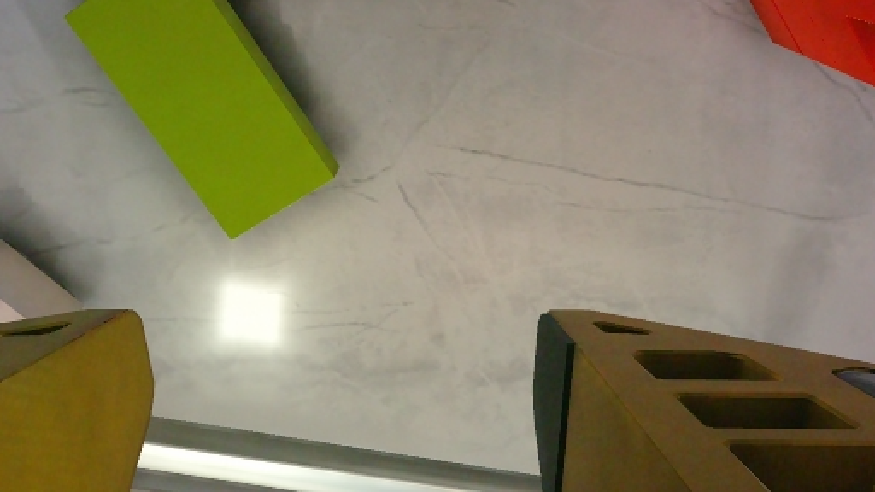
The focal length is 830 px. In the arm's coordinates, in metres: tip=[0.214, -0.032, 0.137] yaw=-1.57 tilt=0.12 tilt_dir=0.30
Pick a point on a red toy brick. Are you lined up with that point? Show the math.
Red toy brick: at (766, 11)
Where the gripper would land: (408, 130)
Gap right in the image ≈ 0.081 m
Gap up in the image ≈ 0.030 m
Image right, in the arm's axes = (cos(yaw), sin(yaw)) = (cos(-1.57), sin(-1.57)) = (0.001, -1.000)
Image up, in the arm's axes = (-sin(yaw), cos(yaw)) = (1.000, 0.001)
Move = gap right × image right + gap up × image up = 0.081 × (0.001, -1.000) + 0.030 × (1.000, 0.001) = (0.030, -0.081) m
New position = tip + move = (0.214, -0.032) + (0.030, -0.081) = (0.244, -0.113) m
Length of the move = √(0.030² + (-0.081)²) = 0.086 m
Lined up (within 0.02 m)? 0.086 ≥ 0.02, so no
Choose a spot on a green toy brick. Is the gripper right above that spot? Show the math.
Green toy brick: at (277, 161)
Where the gripper would land: (408, 130)
Gap right in the image ≈ -0.031 m
Gap up in the image ≈ -0.005 m
Image right, in the arm's axes = (cos(yaw), sin(yaw)) = (cos(-1.57), sin(-1.57)) = (0.001, -1.000)
Image up, in the arm's axes = (-sin(yaw), cos(yaw)) = (1.000, 0.001)
Move = gap right × image right + gap up × image up = -0.031 × (0.001, -1.000) + (-0.005) × (1.000, 0.001) = (-0.005, 0.031) m
New position = tip + move = (0.214, -0.032) + (-0.005, 0.031) = (0.209, -0.001) m
Length of the move = √((-0.005)² + 0.031²) = 0.031 m
Lined up (within 0.02 m)? 0.031 ≥ 0.02, so no
